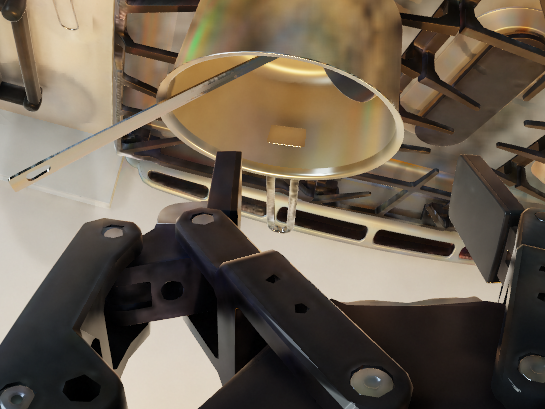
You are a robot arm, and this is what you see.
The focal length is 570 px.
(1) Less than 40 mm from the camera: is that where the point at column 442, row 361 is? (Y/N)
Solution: N.
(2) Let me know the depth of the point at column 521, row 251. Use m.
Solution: 0.103
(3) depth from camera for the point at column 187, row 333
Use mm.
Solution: 772
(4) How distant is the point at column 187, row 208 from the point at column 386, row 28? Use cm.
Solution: 27.1
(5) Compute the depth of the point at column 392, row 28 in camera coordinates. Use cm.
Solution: 36.8
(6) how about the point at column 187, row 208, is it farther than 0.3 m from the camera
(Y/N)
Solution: N.
